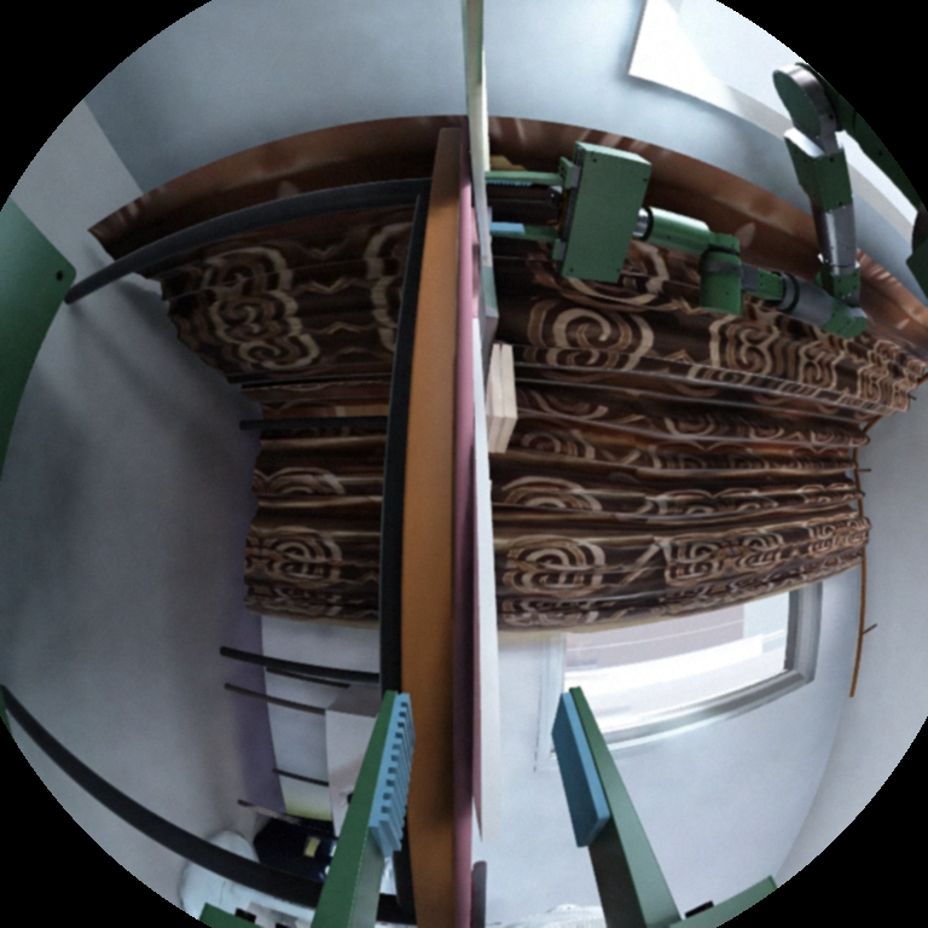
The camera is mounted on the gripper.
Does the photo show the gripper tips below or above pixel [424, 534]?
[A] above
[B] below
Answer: B
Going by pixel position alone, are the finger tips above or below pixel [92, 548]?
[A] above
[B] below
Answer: B
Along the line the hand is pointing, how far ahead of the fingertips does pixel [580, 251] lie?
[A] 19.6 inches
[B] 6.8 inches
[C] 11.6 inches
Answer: C
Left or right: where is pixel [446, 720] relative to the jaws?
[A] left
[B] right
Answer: A
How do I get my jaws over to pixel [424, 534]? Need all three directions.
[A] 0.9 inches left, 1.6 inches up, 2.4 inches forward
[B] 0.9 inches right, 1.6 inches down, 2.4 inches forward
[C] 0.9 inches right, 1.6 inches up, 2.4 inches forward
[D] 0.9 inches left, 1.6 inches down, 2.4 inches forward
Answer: A
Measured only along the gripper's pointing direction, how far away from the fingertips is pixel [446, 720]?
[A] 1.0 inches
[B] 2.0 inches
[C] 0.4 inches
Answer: A
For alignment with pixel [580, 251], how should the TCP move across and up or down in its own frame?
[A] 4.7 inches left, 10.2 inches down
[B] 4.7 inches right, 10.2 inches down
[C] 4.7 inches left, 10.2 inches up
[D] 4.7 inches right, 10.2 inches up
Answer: D
